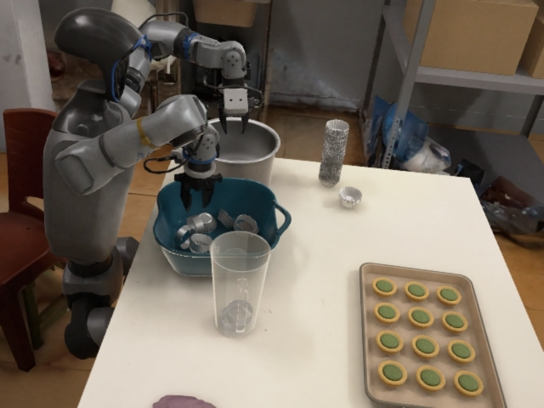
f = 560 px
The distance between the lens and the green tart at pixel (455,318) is 41.4 inches.
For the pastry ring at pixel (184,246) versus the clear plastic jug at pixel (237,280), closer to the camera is the clear plastic jug.
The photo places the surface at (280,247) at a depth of 47.3 inches.
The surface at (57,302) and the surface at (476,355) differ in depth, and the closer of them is the surface at (476,355).
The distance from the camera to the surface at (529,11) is 83.2 inches.
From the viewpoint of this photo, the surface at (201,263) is 41.6 inches away.
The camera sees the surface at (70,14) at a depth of 35.6 inches.
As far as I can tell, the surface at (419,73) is 86.7 inches from the camera.
